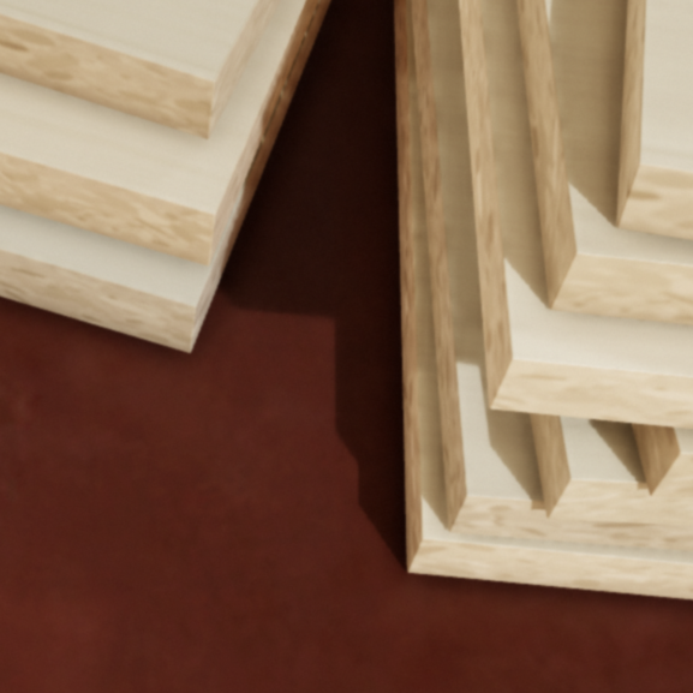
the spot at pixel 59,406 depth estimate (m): 0.32
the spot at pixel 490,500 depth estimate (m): 0.28
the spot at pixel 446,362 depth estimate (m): 0.31
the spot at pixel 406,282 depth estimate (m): 0.35
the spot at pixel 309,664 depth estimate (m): 0.29
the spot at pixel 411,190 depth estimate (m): 0.35
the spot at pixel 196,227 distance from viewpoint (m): 0.31
